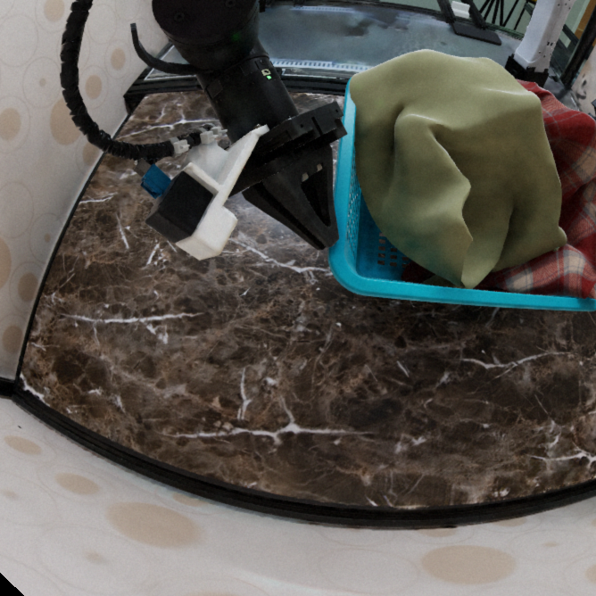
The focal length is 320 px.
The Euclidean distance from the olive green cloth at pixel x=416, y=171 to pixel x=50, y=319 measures 61.1 cm.
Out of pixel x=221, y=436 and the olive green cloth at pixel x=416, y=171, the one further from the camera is pixel x=221, y=436.
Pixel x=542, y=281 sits 28.5 cm from the camera.
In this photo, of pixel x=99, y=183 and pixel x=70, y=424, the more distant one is pixel x=99, y=183.
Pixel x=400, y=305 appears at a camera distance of 43.0 cm.
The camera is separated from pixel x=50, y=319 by 46.6 cm.
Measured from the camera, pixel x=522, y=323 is 40.2 cm away.
